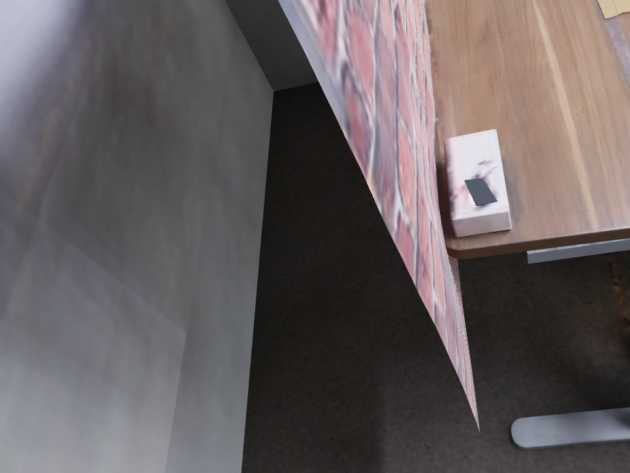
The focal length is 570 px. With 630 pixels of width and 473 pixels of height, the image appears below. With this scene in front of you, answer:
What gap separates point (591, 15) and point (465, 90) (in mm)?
235

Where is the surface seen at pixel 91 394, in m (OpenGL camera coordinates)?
(-0.424, -0.300, -1.100)

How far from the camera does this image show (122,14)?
146.0cm

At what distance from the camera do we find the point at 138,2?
1543 mm

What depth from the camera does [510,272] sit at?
1640 millimetres

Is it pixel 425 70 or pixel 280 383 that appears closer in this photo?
pixel 425 70

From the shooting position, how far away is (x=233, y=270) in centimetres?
176.7

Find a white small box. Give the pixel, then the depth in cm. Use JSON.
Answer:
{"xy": [482, 185], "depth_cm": 72.6}

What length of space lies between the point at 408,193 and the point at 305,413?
4.092ft

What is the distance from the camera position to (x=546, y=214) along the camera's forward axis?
72.7 centimetres

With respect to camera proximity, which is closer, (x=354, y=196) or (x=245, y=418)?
(x=245, y=418)

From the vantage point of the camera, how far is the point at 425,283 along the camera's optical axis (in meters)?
0.514

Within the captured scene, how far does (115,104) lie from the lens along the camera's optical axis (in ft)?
4.452

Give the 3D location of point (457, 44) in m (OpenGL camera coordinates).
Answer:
(0.239, 0.321, -0.957)

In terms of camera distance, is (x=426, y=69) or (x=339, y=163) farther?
(x=339, y=163)

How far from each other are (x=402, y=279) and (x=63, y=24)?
1.108 meters

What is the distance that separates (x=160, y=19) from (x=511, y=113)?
1.162 metres

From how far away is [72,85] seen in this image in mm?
1228
